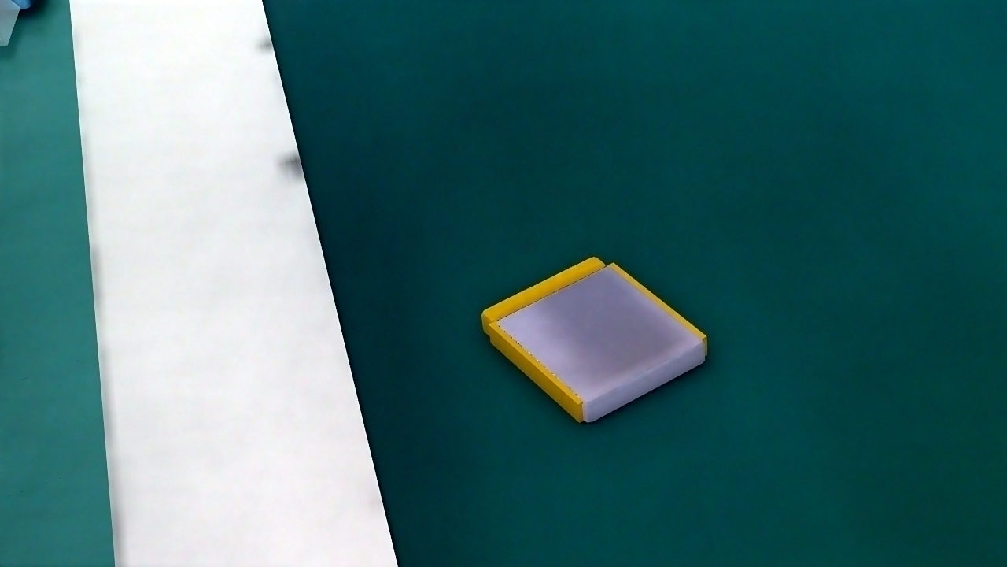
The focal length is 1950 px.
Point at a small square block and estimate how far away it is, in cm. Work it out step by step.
Location: (550, 324)
Opposite edges: (524, 373), (661, 300)
Apparent size = √((661 - 524)² + (373 - 300)²) = 155 px
True size ≈ 2.4 cm
Depth = focal length · true size / apparent size = 1950 · 2.4 / 155 = 30.2 cm
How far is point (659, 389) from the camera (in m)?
0.284
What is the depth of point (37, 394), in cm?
29.3
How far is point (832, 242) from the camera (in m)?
0.308
